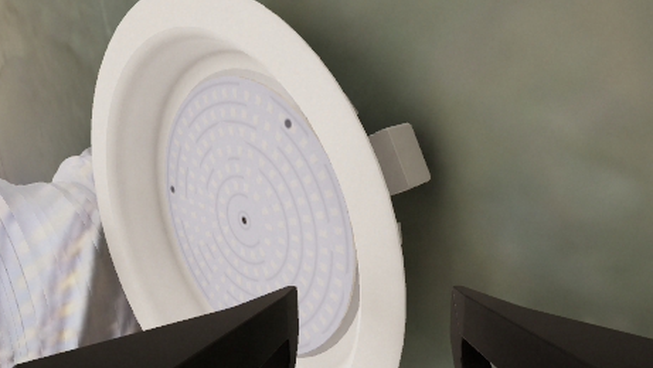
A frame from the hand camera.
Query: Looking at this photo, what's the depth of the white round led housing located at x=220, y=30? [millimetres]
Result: 157 mm
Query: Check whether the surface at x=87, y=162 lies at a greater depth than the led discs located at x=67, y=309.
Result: yes
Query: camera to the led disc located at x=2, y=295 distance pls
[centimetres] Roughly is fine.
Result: 22 cm
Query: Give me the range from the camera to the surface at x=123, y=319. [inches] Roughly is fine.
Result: 10 in
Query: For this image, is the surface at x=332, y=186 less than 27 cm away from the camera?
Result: yes
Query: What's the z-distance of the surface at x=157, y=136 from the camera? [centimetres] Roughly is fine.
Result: 23 cm
